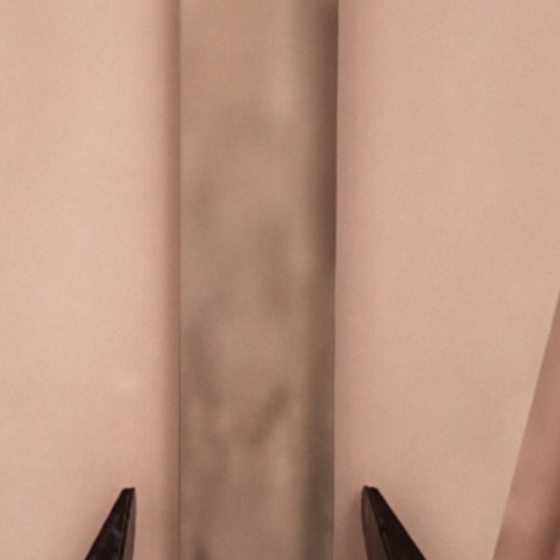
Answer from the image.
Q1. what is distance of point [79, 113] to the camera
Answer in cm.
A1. 15

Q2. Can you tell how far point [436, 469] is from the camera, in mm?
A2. 157

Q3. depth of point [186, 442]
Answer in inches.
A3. 6

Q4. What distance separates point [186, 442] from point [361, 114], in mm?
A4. 61

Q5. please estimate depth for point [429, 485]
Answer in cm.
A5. 16

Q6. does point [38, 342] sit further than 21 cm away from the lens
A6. No

